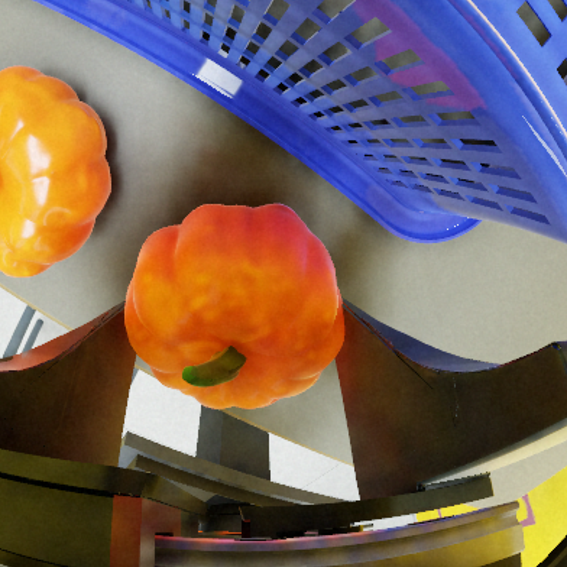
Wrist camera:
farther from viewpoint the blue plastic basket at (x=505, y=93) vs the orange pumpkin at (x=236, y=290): The orange pumpkin.
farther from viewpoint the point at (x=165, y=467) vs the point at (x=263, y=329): The point at (x=165, y=467).
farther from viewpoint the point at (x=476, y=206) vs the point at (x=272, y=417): The point at (x=272, y=417).
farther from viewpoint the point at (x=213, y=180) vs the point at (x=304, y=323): The point at (x=213, y=180).
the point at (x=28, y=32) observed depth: 10 cm.
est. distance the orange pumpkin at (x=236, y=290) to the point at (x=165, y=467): 20 cm.
